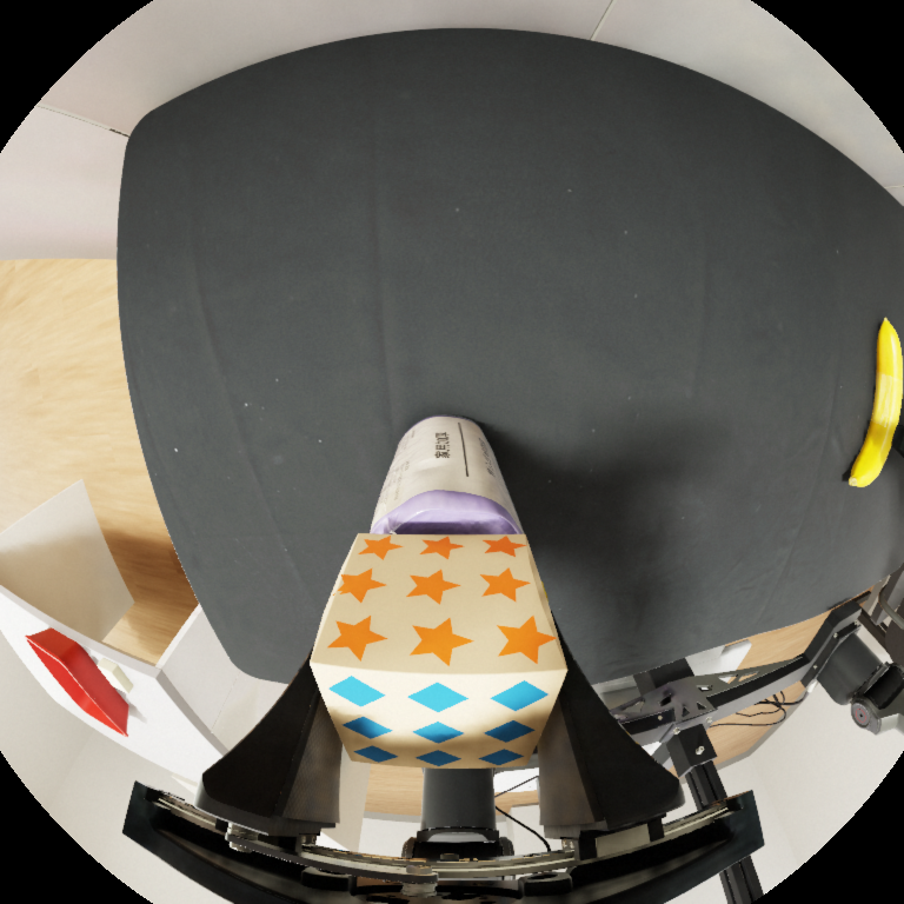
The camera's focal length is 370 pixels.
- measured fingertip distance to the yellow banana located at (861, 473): 45.0cm
